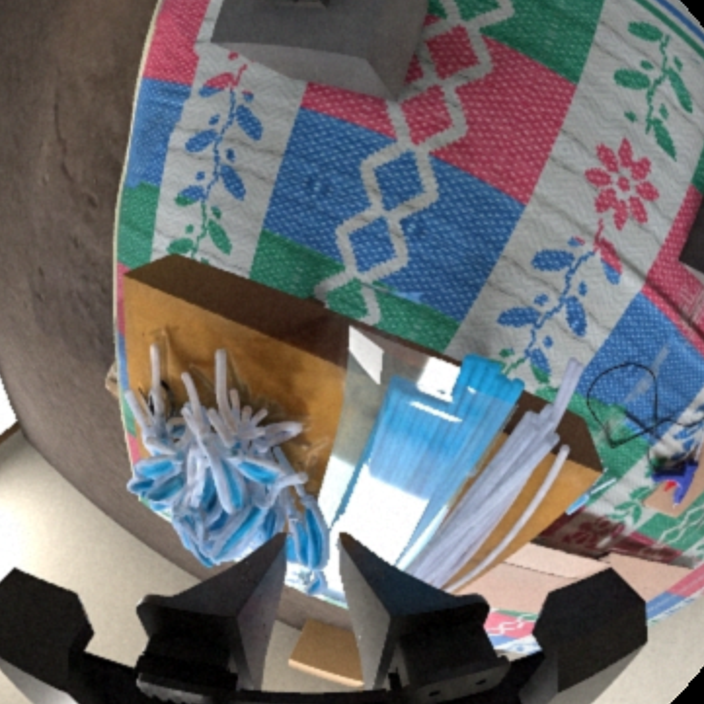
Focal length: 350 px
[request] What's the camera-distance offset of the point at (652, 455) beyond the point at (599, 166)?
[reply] ~5.8 inches
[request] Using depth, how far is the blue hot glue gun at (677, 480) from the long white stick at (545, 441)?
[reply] ~23.3 inches
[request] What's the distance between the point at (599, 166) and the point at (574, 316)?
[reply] ~7.7 inches
